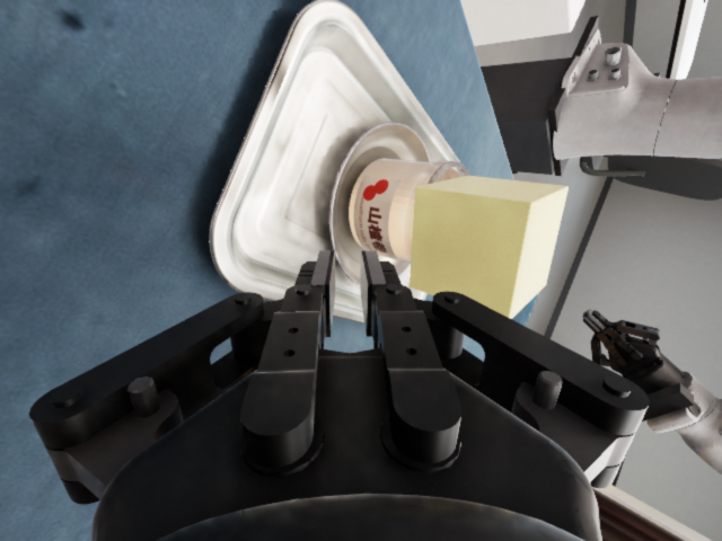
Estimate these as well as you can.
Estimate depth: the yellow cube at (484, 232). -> Its depth is about 19.7 cm.
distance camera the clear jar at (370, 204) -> 25.6 cm.
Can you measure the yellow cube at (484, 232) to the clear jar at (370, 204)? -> Around 9.0 cm, point to point.
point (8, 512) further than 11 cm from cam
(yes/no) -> yes
